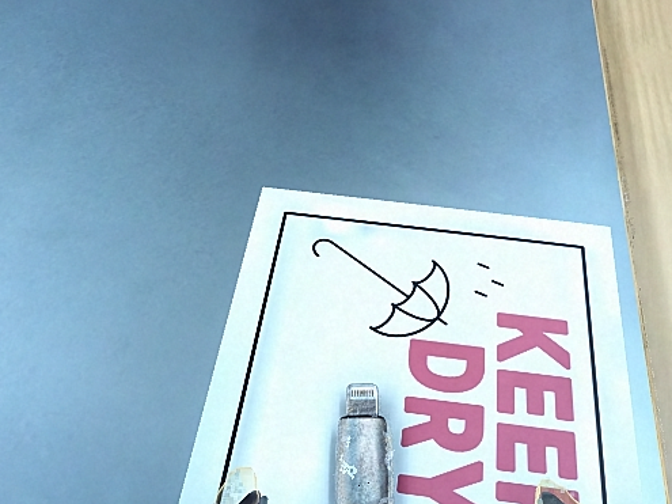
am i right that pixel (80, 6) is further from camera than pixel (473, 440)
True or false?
True

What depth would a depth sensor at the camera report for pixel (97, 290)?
About 0.148 m

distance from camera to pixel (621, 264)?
About 0.151 m

